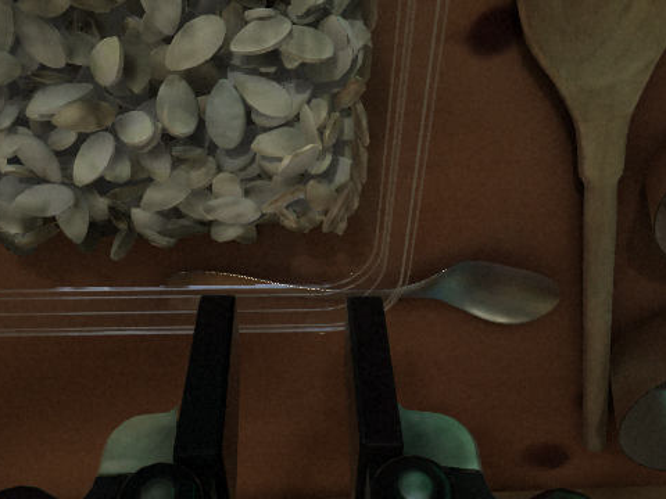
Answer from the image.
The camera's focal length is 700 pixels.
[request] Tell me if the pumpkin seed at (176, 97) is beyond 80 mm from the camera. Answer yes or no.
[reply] yes
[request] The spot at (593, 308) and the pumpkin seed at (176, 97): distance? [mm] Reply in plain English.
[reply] The actual distance between the spot at (593, 308) and the pumpkin seed at (176, 97) is close to 211 mm.
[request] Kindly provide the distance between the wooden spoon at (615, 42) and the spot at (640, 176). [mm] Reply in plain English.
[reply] The vector from the wooden spoon at (615, 42) to the spot at (640, 176) has a length of 68 mm.
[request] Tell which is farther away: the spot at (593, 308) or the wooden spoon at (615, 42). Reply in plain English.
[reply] Checking the spot at (593, 308) against the wooden spoon at (615, 42), the farther from the camera turns out to be the spot at (593, 308).
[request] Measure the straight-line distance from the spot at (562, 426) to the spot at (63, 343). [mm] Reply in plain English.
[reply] A string stretched from the spot at (562, 426) to the spot at (63, 343) would measure 266 mm.
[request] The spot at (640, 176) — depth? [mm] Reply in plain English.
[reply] The range from the camera to the spot at (640, 176) is 286 mm.
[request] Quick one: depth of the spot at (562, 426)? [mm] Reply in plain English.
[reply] The range from the camera to the spot at (562, 426) is 391 mm.
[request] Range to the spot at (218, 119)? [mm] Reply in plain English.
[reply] In this image, the depth of the spot at (218, 119) is roughly 202 mm.
